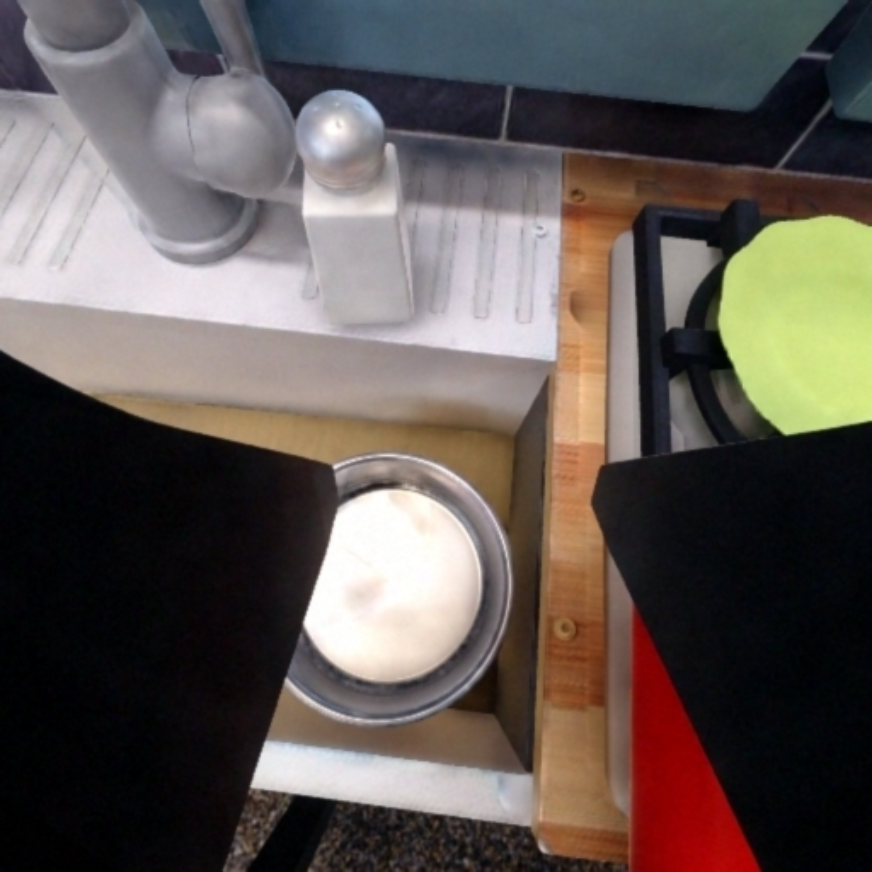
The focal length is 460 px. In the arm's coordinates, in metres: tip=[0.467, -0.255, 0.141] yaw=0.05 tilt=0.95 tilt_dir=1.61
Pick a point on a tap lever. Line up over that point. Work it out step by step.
Tap lever: pixel (229, 118)
Where the gripper would land: (446, 537)
Gap right in the picture ≈ -0.073 m
Gap up in the picture ≈ 0.121 m
Picture right, in the arm's axes = (cos(yaw), sin(yaw)) = (cos(0.05), sin(0.05)) = (0.999, 0.050)
Picture up, in the arm's axes = (-sin(yaw), cos(yaw)) = (-0.050, 0.999)
Move = gap right × picture right + gap up × picture up = -0.073 × (0.999, 0.050) + 0.121 × (-0.050, 0.999) = (-0.079, 0.117) m
Target = tip + move = (0.467, -0.255) + (-0.079, 0.117) = (0.388, -0.138) m
Length of the move = √((-0.079)² + 0.117²) = 0.141 m
Already lined up (within 0.02 m)? 0.141 ≥ 0.02, so no
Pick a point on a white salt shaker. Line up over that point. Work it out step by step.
White salt shaker: pixel (356, 186)
Where the gripper would land: (446, 537)
Gap right in the picture ≈ -0.030 m
Gap up in the picture ≈ 0.088 m
Picture right, in the arm's axes = (cos(yaw), sin(yaw)) = (cos(0.05), sin(0.05)) = (0.999, 0.050)
Picture up, in the arm's axes = (-sin(yaw), cos(yaw)) = (-0.050, 0.999)
Move = gap right × picture right + gap up × picture up = -0.030 × (0.999, 0.050) + 0.088 × (-0.050, 0.999) = (-0.034, 0.086) m
Target = tip + move = (0.467, -0.255) + (-0.034, 0.086) = (0.433, -0.169) m
Length of the move = √((-0.034)² + 0.086²) = 0.092 m
Already lined up (within 0.02 m)? 0.092 ≥ 0.02, so no
